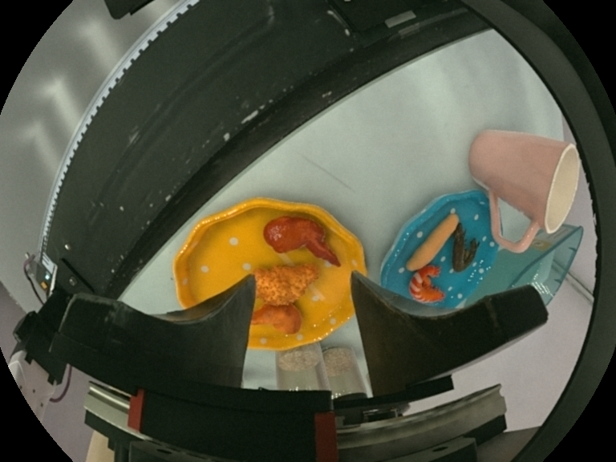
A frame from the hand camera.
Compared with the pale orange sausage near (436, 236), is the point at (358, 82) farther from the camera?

No.

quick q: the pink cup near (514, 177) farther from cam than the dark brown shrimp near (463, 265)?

No.

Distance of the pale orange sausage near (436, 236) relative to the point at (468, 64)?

Approximately 8 inches.

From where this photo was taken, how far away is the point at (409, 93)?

Approximately 6 inches.

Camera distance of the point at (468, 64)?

Approximately 6 inches.

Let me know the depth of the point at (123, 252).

Approximately 7 inches.

